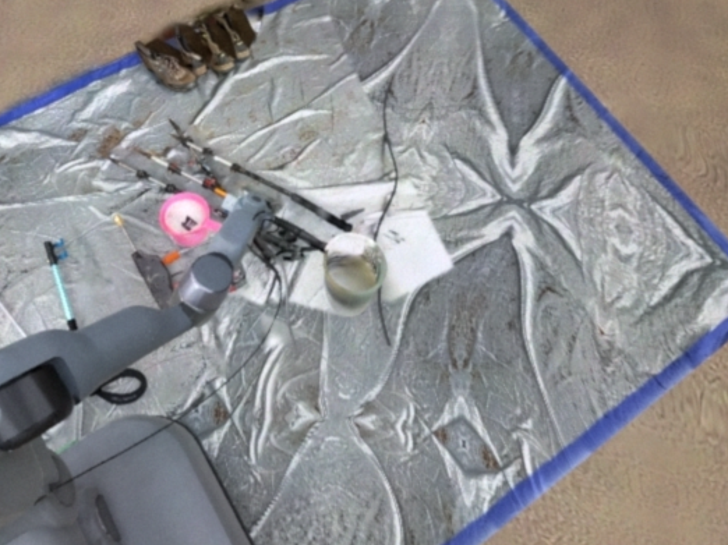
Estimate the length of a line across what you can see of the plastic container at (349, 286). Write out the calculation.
Real span ≈ 16.6 cm
Opposite edges: (323, 274), (385, 274)
Span in pixels = 385 − 323 = 62 px
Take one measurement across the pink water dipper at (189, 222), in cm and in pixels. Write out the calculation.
Real span ≈ 16.6 cm
Opposite edges: (171, 196), (202, 240)
Span in pixels = √((202 − 171)² + (240 − 196)²) = 54 px
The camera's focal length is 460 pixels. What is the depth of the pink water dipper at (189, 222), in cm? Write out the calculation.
Depth = focal length × real span / span in pixels = 460 × 16.6 / 54 = 141.4 cm
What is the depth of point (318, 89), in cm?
175.6
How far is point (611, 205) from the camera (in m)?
1.574
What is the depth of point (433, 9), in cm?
194.9
